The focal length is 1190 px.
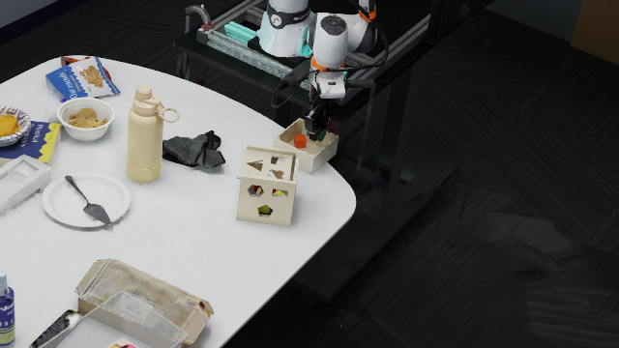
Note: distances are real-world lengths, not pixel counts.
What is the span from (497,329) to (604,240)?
703 millimetres

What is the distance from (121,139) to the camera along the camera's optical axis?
10.603 feet

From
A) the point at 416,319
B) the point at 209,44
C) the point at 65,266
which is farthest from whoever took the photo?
the point at 416,319

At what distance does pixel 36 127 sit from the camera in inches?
124.27

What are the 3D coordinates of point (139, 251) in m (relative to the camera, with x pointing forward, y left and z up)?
(2.877, 0.412, -0.189)

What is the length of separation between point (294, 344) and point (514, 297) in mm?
817

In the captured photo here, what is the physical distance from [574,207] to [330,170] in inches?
62.92

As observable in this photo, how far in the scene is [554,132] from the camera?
16.096 feet

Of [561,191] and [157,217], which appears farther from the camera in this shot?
[561,191]

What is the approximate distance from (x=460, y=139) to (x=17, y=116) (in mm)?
2155

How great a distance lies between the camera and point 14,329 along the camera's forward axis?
2.57 m

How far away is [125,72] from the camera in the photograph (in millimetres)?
3501

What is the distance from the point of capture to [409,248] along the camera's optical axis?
13.761 ft

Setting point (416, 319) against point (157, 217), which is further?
point (416, 319)

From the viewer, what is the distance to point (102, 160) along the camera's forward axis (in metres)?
3.15

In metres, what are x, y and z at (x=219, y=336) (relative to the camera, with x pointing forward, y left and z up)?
(2.681, 0.204, -0.368)

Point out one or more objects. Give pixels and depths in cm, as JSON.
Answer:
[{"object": "white bowl", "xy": [62, 116], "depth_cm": 320.7}, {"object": "white plate", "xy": [61, 200], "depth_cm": 299.2}, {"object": "black cloth", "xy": [192, 148], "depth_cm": 316.1}, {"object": "cream water bottle", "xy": [140, 166], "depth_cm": 305.3}, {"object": "white tray", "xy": [26, 170], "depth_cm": 301.8}, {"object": "corn chip", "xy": [5, 122], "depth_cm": 310.6}]

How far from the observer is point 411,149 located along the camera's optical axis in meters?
4.69
